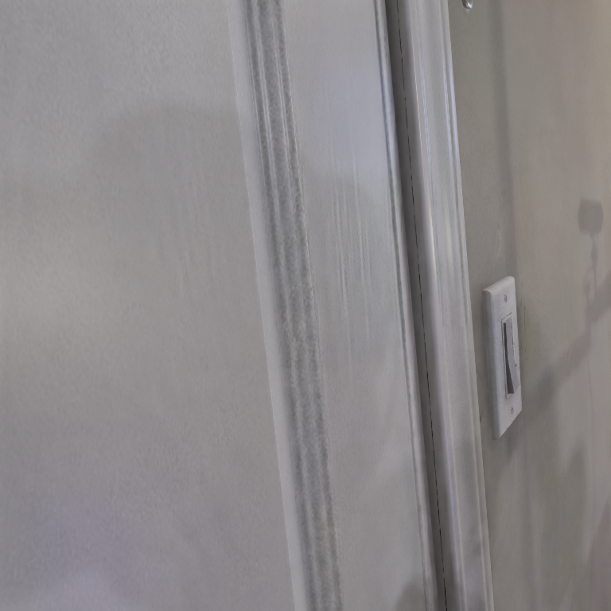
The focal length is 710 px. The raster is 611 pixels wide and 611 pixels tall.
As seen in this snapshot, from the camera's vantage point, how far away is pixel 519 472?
0.659m

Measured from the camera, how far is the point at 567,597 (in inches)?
33.11

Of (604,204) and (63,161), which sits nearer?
(63,161)

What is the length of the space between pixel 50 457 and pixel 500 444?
0.462m

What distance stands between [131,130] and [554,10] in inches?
28.45

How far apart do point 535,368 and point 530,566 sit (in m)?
0.191

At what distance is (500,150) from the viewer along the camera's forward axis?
61.6 centimetres

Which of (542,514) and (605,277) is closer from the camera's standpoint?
(542,514)

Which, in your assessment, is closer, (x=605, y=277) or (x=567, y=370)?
(x=567, y=370)

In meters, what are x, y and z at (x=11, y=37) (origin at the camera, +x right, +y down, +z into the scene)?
(-0.086, -0.078, 0.208)

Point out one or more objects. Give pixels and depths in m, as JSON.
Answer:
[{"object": "light switch rocker", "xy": [511, 363], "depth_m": 0.598}]

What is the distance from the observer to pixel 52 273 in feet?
0.721

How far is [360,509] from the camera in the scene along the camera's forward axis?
39.7 cm

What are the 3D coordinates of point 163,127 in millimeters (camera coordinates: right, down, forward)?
(-52, -66, 263)

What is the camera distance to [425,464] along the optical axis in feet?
1.581

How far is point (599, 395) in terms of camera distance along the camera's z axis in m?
1.046

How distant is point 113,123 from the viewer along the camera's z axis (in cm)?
24.2

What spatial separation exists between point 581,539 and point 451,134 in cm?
65.9
